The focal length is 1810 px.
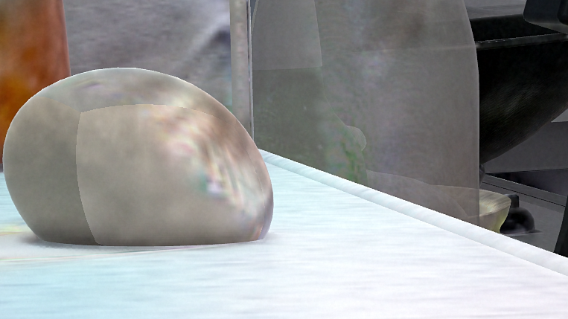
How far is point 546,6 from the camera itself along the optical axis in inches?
30.64

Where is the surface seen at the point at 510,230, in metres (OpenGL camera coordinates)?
(0.192, -0.060, -1.532)

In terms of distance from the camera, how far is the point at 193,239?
0.390 m

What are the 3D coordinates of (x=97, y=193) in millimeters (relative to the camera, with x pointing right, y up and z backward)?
(-40, -7, -383)

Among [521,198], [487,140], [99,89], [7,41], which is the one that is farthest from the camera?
[521,198]

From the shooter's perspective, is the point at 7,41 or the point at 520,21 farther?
the point at 520,21

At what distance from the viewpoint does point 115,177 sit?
38.2 cm

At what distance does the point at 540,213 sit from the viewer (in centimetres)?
166.6

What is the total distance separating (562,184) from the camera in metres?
2.113

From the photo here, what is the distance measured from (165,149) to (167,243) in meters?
0.021

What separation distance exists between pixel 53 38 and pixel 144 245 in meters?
0.185

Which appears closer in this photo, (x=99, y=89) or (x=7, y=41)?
(x=99, y=89)

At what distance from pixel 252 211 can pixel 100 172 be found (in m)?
0.036

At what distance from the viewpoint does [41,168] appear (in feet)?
1.261

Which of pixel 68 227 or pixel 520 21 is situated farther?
pixel 520 21

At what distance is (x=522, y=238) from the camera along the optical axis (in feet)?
4.977

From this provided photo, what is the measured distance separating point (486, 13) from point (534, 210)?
0.391 meters

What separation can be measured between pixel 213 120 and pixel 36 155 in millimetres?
39

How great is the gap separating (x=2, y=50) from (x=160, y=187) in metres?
0.175

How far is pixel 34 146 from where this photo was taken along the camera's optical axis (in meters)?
0.385

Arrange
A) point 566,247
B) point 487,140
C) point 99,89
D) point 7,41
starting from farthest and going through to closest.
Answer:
point 487,140 > point 566,247 > point 7,41 > point 99,89

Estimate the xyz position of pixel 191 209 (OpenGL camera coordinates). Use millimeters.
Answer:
(-20, -11, -387)

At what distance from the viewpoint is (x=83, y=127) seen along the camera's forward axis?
38.2 centimetres
